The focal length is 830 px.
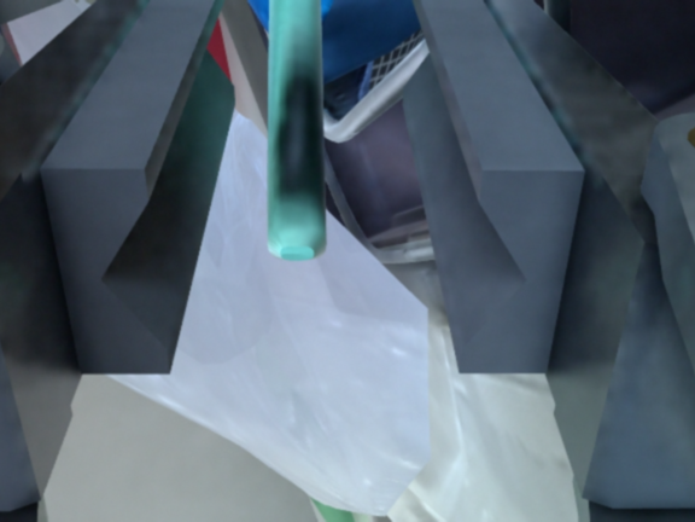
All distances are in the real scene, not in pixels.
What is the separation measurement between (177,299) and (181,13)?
0.119ft

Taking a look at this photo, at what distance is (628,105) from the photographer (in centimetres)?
6.9

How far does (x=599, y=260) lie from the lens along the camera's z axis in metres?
0.057

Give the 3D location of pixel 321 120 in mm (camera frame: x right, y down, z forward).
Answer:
(-3, -17, 98)

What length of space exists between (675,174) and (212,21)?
0.065m

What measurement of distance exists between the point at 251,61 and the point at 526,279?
30.2cm

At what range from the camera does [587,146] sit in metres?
0.062

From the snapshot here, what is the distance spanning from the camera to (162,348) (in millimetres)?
68

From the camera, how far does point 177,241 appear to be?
8.0 centimetres

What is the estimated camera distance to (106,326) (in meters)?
0.067

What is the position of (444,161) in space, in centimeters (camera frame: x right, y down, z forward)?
(1.1, -1.1, 9.3)

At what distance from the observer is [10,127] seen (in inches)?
2.50

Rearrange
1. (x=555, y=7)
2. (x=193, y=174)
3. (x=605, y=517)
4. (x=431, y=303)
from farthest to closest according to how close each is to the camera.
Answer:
(x=431, y=303), (x=555, y=7), (x=193, y=174), (x=605, y=517)

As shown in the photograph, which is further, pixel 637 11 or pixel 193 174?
pixel 637 11

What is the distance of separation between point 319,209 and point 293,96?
1.3 cm

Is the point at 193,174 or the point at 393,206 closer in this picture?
the point at 193,174

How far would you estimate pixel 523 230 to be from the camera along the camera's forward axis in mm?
63
